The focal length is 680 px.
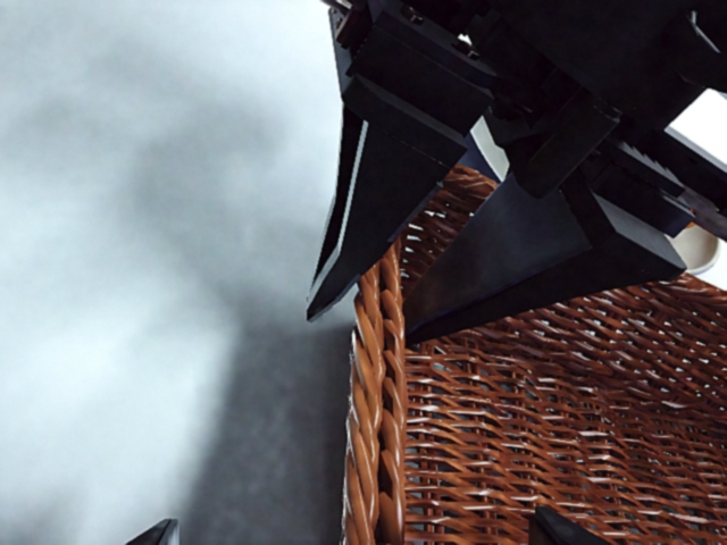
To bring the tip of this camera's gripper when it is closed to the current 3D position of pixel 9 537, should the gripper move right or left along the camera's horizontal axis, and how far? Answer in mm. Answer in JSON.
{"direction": "left", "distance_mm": 84}

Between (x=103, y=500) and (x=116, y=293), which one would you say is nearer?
(x=103, y=500)

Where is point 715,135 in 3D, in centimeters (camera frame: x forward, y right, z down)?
(61.8, 32.1, -12.5)

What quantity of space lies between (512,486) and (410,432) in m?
0.042

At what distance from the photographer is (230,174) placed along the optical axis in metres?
0.275

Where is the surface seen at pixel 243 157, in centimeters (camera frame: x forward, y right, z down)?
(28.5, -5.1, -4.9)

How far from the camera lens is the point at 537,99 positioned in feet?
0.475

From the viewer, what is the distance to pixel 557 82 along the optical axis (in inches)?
5.62

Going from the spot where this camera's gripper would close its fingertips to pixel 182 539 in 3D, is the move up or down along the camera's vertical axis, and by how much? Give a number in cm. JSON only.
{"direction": "down", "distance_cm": 2.1}

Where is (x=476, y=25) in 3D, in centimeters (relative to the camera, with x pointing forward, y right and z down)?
(15.2, 2.5, -5.6)

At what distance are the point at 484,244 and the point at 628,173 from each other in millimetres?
42

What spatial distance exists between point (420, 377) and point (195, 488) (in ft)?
0.282

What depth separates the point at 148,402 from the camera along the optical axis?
20.1cm

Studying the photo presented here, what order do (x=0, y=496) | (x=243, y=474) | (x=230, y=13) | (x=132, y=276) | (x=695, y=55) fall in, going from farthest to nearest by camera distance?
(x=230, y=13) > (x=132, y=276) > (x=243, y=474) > (x=0, y=496) > (x=695, y=55)

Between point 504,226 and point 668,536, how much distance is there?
0.153 metres

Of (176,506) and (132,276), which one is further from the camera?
(132,276)

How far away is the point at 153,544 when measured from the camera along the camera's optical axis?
11.2cm

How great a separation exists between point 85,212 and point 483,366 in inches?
6.12

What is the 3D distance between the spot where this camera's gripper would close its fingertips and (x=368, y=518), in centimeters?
1.1

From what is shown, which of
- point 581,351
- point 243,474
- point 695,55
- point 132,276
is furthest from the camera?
point 581,351

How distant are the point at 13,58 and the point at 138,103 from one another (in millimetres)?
46

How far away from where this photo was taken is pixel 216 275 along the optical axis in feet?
0.793

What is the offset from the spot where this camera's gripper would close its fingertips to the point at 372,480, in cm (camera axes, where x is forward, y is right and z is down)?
(1.6, 0.3, -0.8)

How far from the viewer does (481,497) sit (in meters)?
0.223

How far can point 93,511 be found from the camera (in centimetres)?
17.7

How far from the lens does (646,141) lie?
17.3cm

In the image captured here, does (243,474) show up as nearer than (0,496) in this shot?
No
